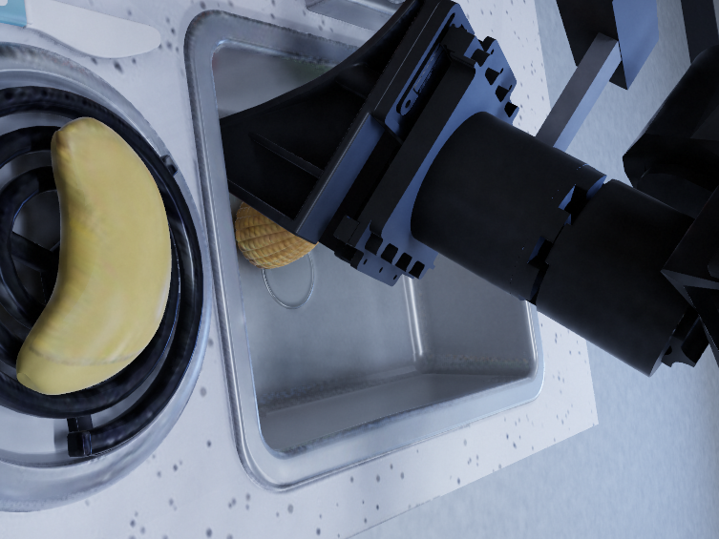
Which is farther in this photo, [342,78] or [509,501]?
[509,501]

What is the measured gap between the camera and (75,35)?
0.299 meters

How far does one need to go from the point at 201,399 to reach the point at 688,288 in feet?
0.538

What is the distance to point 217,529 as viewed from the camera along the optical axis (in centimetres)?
32.4

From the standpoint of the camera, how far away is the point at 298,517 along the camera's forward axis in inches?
14.14

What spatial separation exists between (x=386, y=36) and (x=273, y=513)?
0.180 m

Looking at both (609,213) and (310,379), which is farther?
(310,379)

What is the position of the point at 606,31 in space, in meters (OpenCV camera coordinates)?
(0.091, -0.088, 0.351)

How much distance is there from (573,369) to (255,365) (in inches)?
8.94

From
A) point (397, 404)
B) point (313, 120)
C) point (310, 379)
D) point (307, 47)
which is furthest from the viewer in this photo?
point (310, 379)

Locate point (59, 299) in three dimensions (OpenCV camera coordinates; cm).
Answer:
(-7.7, 0.8, 24.1)

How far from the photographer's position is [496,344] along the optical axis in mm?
550

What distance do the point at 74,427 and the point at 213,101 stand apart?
13.6cm

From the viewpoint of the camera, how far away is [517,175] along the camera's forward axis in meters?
0.340

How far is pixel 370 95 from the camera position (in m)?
0.341

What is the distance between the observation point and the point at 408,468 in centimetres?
42.4

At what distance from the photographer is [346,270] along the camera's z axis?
52.2cm
